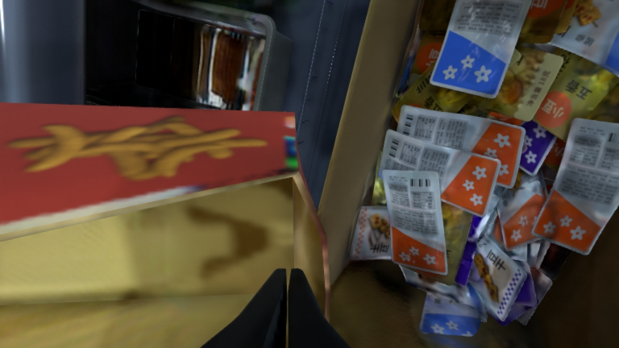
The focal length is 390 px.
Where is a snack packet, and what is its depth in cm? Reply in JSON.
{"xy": [584, 153], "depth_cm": 34.1}
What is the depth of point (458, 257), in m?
0.423
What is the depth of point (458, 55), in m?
0.362
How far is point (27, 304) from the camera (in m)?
0.143
